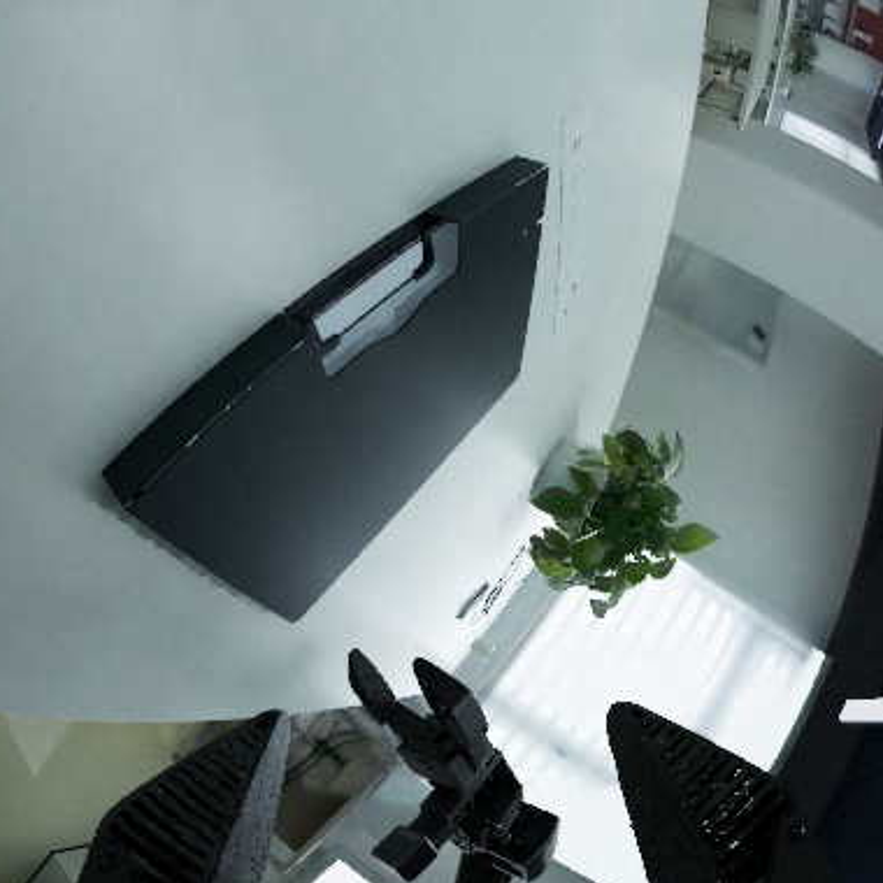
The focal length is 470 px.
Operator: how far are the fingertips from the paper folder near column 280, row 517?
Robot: 16.9 cm
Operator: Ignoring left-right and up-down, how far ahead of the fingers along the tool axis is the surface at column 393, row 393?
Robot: 19.7 cm
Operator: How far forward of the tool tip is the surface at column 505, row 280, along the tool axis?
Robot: 26.6 cm
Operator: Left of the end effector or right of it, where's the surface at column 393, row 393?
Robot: Left
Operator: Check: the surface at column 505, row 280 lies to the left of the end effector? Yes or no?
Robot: No
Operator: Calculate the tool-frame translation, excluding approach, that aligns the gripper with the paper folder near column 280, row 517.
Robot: Left 8.6 cm, then down 3.0 cm
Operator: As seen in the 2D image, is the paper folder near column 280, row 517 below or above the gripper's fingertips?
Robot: Above
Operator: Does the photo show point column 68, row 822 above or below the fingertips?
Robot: Below
